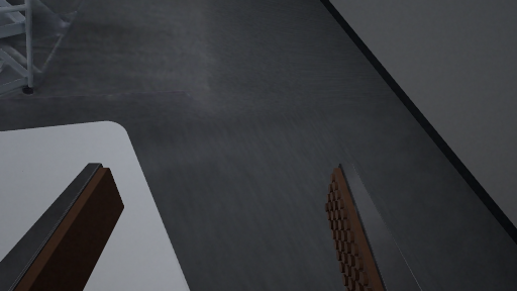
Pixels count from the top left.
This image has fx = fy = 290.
Q: Should the jaws be shifted right to match up with the point at [30, 198]?
A: no
Q: Should the jaws be shifted right to match up with the point at [135, 226]?
A: no
Q: Should the jaws be shifted right to match up with the point at [136, 218]?
A: no
